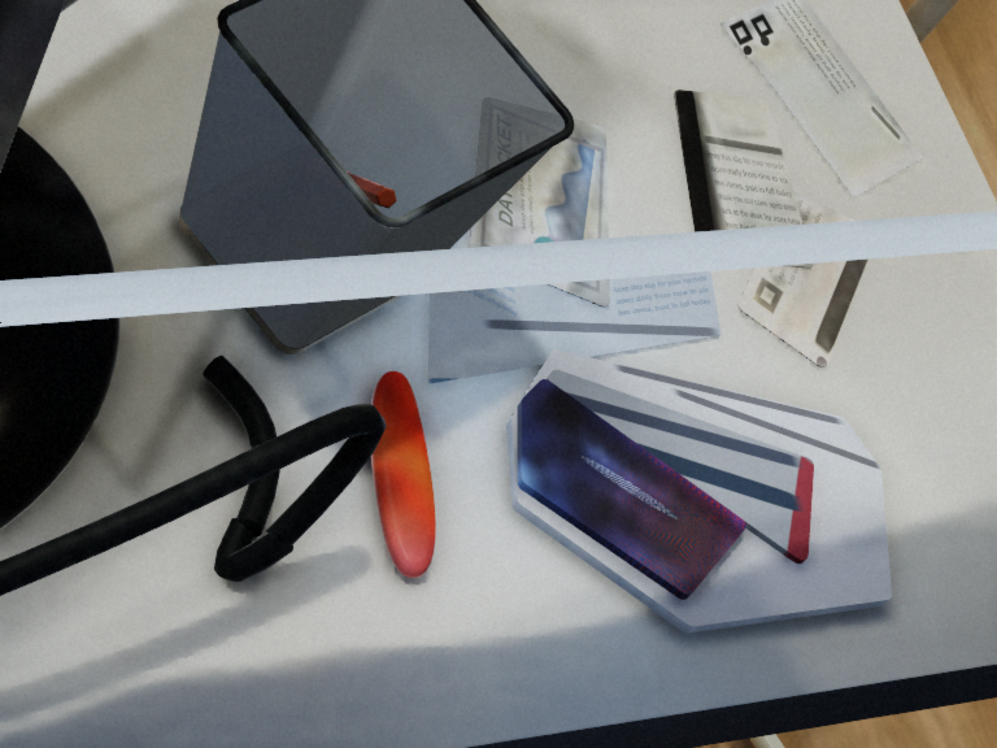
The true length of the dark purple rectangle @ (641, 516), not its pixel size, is 8.7 cm.
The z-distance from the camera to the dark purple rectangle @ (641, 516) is 103.1 cm.
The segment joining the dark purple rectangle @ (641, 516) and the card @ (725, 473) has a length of 4.4 cm.
